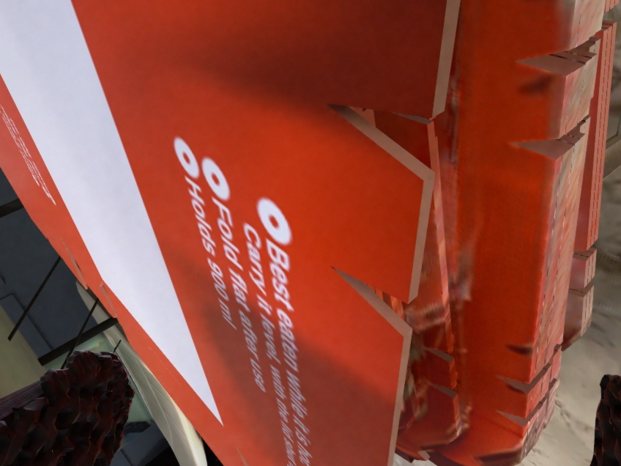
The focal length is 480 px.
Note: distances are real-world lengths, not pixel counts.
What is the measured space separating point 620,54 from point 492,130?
530mm

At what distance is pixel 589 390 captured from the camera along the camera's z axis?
801 millimetres

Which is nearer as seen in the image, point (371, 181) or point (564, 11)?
point (371, 181)

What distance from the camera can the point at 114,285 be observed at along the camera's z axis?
21.3cm

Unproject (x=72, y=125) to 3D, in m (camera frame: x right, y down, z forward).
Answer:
(-0.060, -0.027, 0.123)

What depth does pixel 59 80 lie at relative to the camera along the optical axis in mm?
110

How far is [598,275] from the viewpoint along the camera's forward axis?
67.8cm

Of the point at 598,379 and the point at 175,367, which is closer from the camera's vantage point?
the point at 175,367

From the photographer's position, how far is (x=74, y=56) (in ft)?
0.304

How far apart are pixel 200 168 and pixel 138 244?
0.069 meters

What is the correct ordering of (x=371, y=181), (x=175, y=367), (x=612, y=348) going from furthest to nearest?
(x=612, y=348) → (x=175, y=367) → (x=371, y=181)

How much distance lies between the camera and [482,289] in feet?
0.505

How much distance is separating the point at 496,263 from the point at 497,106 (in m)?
0.051

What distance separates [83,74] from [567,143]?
11.4cm

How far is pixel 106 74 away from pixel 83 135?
0.040 m

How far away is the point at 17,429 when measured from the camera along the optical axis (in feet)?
0.231

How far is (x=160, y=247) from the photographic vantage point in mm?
115

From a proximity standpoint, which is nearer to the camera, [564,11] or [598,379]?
[564,11]

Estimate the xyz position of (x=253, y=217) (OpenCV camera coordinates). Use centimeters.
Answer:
(-0.8, -0.2, 6.7)

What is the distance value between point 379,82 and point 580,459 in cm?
110.4

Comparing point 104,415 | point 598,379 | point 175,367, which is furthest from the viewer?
point 598,379

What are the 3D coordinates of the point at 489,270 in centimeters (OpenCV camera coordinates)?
(5.6, 1.2, 14.7)

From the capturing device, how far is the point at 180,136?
0.236 feet
